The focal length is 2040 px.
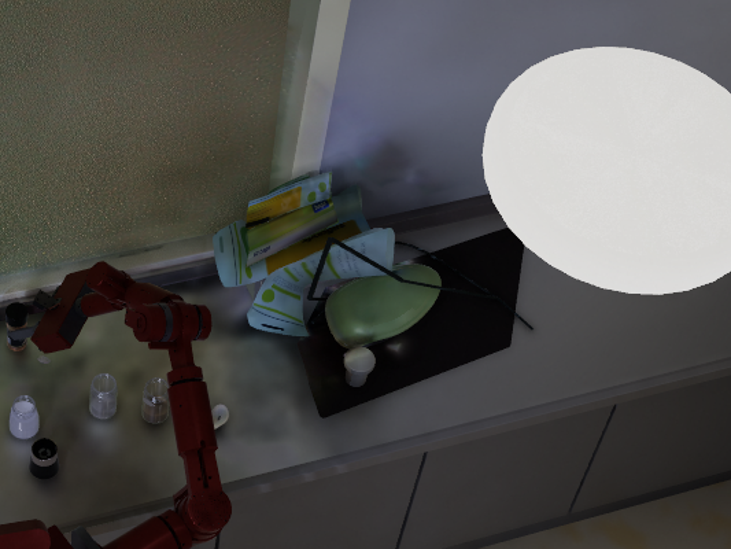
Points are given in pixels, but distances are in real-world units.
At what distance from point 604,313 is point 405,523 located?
25.37 inches

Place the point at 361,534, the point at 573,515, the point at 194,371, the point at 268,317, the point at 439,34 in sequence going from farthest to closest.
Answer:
the point at 573,515
the point at 361,534
the point at 268,317
the point at 439,34
the point at 194,371

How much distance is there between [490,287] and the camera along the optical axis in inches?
163.92

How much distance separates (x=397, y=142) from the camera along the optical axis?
3987 millimetres

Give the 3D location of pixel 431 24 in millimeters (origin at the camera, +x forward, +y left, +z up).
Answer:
(3721, -120, 457)

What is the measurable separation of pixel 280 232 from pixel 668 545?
136.6 cm

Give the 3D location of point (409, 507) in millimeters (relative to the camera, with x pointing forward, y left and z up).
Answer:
(4326, -93, -494)

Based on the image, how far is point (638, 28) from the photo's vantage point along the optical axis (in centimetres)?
396.1

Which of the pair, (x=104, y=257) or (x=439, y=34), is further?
(x=104, y=257)

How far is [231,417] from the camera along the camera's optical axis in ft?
12.803

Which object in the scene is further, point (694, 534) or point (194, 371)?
point (694, 534)

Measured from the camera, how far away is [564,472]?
4.448 m

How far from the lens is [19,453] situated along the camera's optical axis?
379.8cm

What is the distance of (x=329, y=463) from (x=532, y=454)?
2.022 feet

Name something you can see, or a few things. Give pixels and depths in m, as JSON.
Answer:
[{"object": "whitish-grey cylinder", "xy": [358, 369], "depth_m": 3.917}, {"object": "black cylindrical container", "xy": [39, 464], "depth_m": 3.737}]

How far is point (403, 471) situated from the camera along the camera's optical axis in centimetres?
416.4

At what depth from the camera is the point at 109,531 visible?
3760mm

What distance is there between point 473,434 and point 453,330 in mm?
240
